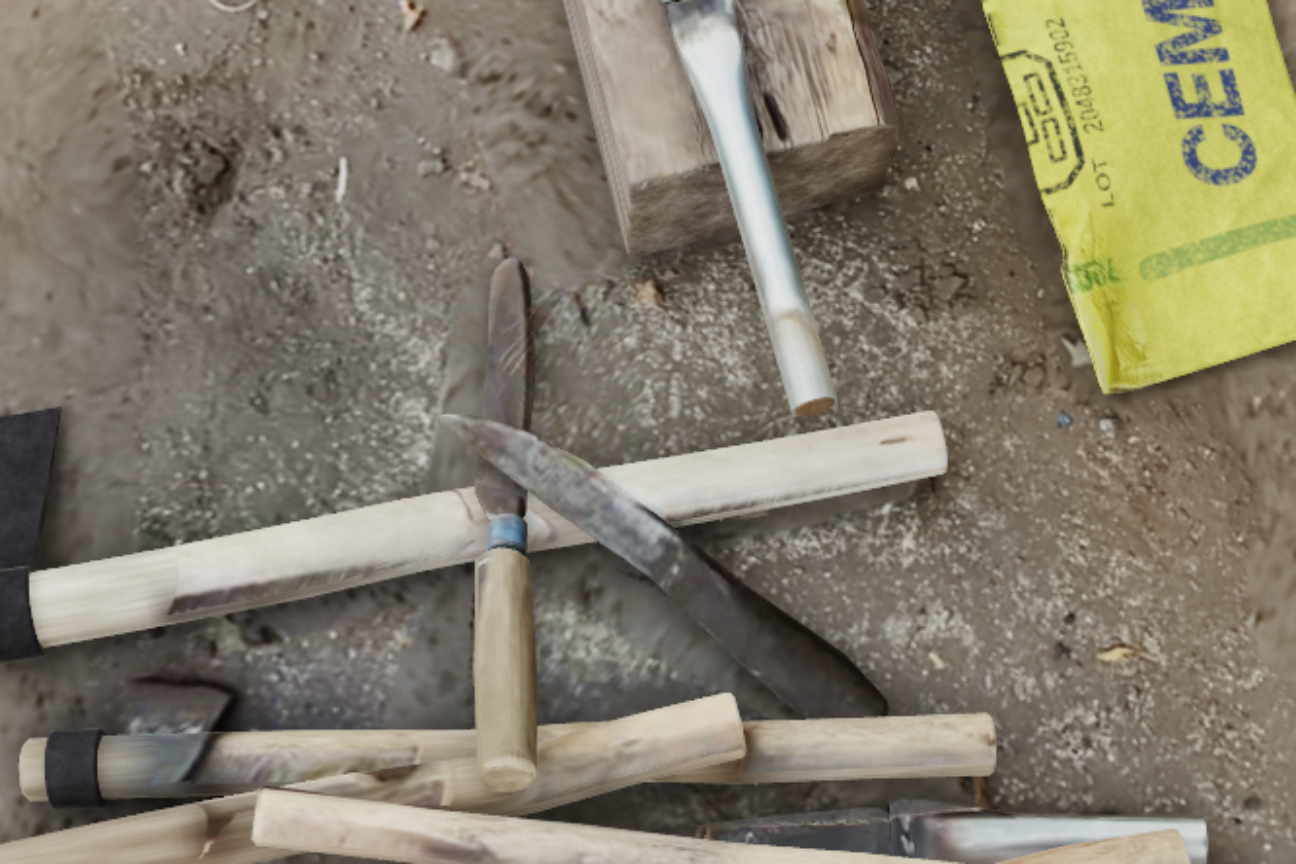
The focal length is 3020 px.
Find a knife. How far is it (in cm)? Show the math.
Pixel: (501, 711)
Edges: (474, 622), (535, 622)
Span in the image = 535 - 474 = 61 px
Physical span: about 3.4 cm
Distance = focal length * physical span / span in the image = 3020 * 3.4 / 61 = 168.3 cm
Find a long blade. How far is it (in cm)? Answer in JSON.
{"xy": [596, 510], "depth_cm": 177.0}
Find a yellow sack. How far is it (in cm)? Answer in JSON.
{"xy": [1151, 220], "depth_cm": 185.9}
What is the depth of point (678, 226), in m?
1.839
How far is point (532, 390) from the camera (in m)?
1.808
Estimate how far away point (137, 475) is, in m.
1.822
